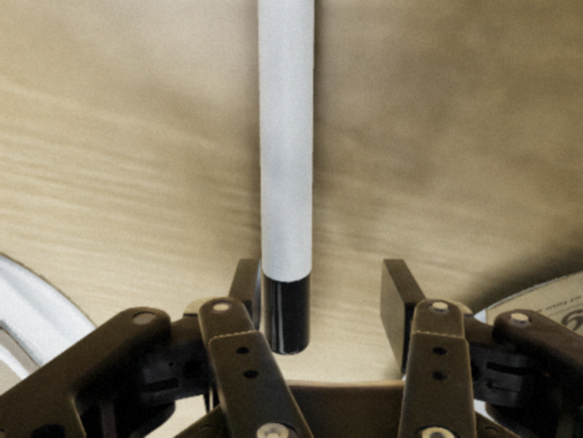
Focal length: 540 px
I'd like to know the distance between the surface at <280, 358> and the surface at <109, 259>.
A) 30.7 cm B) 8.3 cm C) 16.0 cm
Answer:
B
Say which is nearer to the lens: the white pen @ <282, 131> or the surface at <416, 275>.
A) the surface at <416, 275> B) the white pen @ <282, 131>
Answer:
B
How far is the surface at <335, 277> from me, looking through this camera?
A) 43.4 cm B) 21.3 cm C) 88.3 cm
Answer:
B
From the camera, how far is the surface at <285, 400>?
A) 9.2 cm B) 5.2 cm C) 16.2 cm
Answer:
A
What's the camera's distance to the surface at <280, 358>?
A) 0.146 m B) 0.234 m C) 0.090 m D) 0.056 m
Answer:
B
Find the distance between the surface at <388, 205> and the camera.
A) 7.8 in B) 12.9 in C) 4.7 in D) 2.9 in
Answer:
A
